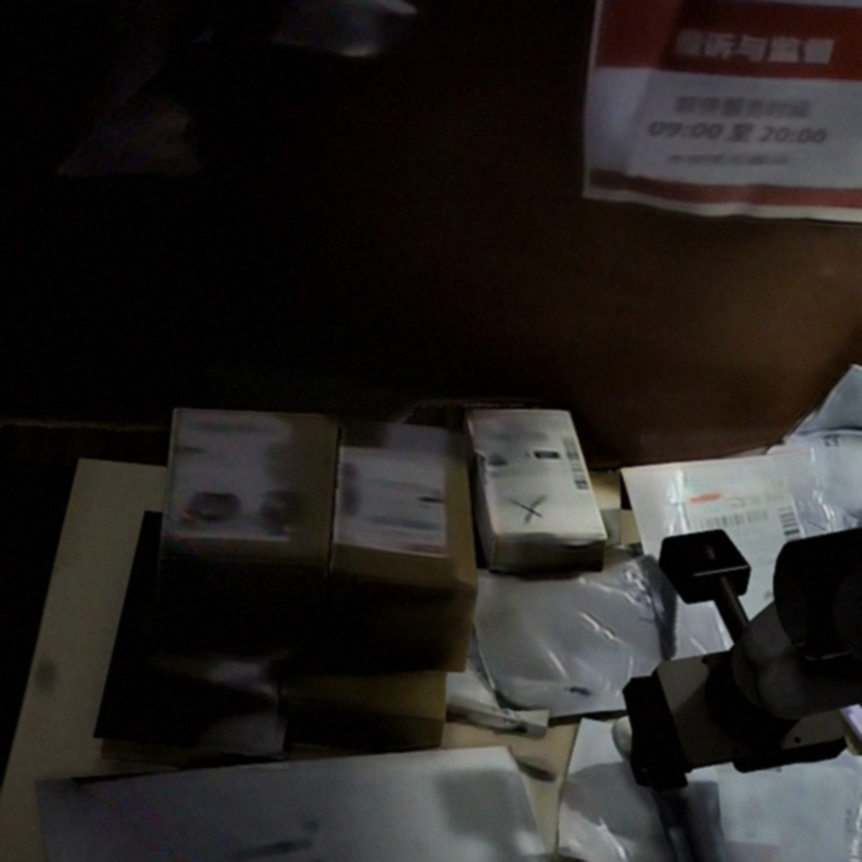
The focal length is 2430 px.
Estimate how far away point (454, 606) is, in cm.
153.6
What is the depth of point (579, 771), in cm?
156.2
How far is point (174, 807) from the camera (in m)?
1.490
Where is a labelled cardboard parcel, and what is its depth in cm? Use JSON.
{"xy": [249, 466], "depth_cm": 157.9}
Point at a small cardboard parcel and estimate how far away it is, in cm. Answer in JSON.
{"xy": [555, 516], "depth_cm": 162.8}
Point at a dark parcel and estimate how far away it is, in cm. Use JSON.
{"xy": [178, 694], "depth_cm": 153.1}
